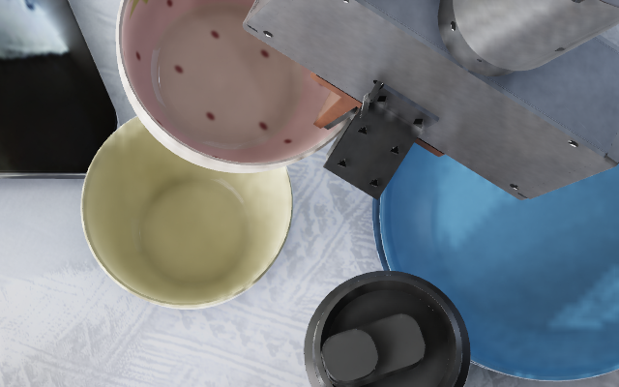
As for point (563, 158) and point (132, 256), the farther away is point (132, 256).
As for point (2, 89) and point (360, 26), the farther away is point (2, 89).
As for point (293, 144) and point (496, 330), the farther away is point (496, 330).
